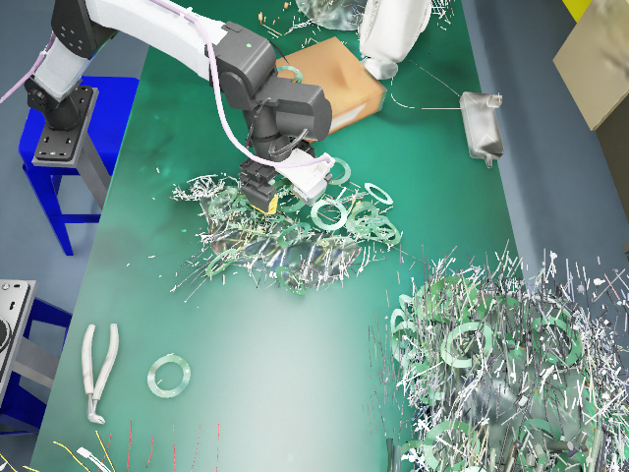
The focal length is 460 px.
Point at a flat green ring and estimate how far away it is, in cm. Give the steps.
Location: (343, 209)
Edge pixels: (326, 199), (341, 227)
Apparent span = √((341 − 326)² + (227 − 199)²) = 32 px
Actual span ≈ 5.8 cm
Distance from the camera = focal length × actual span ÷ apparent span = 460 × 5.8 ÷ 32 = 83.4 cm
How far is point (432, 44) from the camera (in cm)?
120.5
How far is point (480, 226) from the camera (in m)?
0.947
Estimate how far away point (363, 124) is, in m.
1.052
